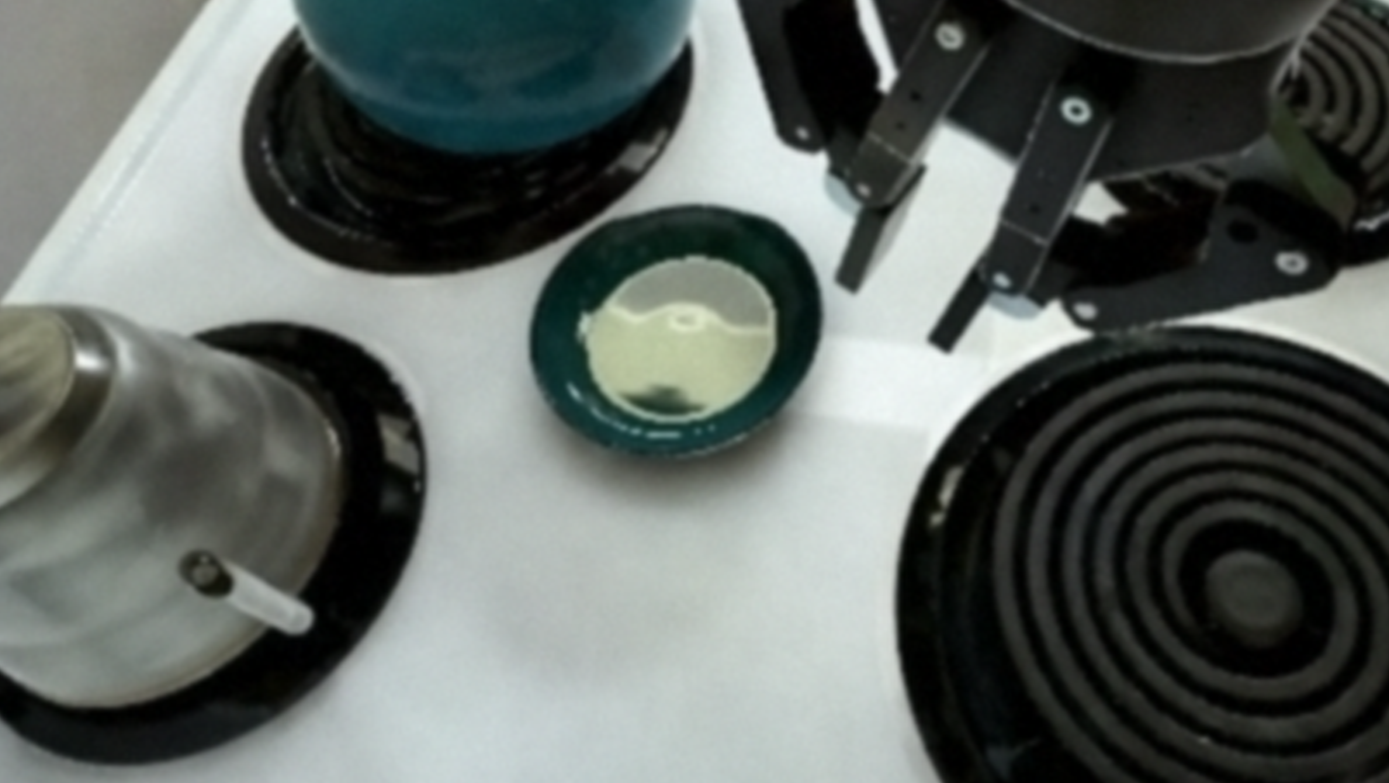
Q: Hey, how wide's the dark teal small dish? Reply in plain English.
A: 0.13 metres
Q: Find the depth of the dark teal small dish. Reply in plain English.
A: I'd say 0.45 metres.
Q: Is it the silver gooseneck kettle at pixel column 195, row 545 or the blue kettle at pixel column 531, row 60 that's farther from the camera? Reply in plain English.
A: My answer is the blue kettle.
